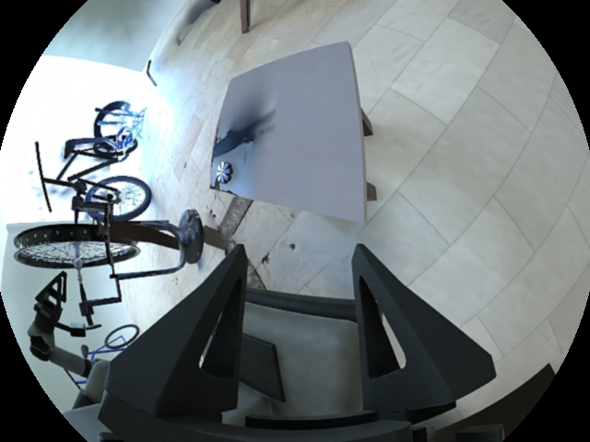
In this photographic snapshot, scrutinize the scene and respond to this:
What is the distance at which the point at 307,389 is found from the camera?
270 millimetres

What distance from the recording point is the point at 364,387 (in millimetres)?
70

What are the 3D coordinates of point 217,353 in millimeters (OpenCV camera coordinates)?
(-34, 57, 74)

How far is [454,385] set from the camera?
2.5 cm

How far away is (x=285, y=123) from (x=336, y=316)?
0.32 meters

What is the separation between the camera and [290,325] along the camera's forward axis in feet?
1.02

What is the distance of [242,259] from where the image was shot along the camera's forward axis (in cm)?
9.3

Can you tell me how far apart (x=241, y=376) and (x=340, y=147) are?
47.1 cm

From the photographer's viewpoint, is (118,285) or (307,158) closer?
(307,158)

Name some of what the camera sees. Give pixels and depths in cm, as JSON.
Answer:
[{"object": "grey topped low stool", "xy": [312, 141], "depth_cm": 22.3}, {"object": "black segmented disc", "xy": [224, 172], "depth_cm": 29.6}]

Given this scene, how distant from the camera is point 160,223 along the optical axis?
0.60 metres

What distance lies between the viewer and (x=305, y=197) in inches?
9.11

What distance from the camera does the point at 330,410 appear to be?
0.801ft

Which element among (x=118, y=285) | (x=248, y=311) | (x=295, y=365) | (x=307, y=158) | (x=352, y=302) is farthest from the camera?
(x=118, y=285)

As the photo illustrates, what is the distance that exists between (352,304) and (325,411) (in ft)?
0.68

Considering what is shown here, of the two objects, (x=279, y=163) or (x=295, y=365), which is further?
(x=295, y=365)

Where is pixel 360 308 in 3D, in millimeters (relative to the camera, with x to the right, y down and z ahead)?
(30, 40, 85)

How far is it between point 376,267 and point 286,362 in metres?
0.31
